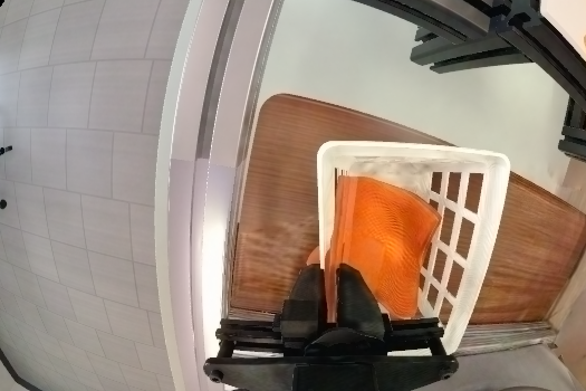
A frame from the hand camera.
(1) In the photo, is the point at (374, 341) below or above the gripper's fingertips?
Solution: below
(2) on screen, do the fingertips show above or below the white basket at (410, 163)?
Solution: below
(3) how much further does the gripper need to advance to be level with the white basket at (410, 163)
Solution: about 5.7 cm
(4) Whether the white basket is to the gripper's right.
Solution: yep
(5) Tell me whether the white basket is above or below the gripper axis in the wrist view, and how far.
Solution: up: 5.7 cm
